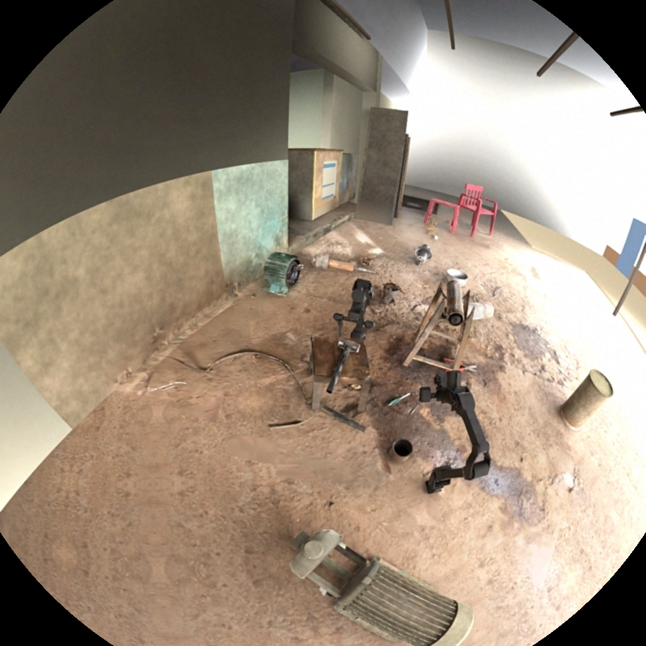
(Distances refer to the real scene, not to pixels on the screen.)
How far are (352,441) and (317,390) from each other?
11.83 inches

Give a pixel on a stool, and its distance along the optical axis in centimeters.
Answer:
[329,353], 122.2 centimeters

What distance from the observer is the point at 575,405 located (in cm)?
105.5

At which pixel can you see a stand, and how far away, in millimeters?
(419, 340), 1418 millimeters

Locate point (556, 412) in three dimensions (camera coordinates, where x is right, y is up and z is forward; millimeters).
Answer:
(1529, -585, 1193)

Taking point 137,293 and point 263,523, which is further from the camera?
point 137,293

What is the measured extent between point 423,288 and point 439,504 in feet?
6.065

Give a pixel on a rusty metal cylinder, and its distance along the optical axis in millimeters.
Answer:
(453, 298), 1334 millimeters

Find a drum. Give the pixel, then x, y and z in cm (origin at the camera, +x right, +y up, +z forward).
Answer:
(583, 403), at (157.5, -48.7, 99.7)

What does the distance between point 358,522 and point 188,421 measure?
918 millimetres

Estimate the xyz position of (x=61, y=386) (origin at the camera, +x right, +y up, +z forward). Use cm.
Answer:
(-136.5, -33.1, 87.4)

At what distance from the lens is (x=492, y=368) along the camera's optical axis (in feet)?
4.954

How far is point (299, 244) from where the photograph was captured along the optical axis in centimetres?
276.7

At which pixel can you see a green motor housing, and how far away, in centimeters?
(288, 269), 194.5 centimeters

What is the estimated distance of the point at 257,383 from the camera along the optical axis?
1391 mm

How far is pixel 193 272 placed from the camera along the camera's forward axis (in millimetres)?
1609

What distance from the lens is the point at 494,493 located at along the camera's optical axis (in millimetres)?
878

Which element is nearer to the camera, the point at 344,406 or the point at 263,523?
the point at 263,523

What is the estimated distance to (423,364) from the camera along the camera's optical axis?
1.544 meters

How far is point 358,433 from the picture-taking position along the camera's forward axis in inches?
46.57

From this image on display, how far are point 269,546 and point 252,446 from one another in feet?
1.533

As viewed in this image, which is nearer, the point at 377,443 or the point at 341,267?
the point at 377,443
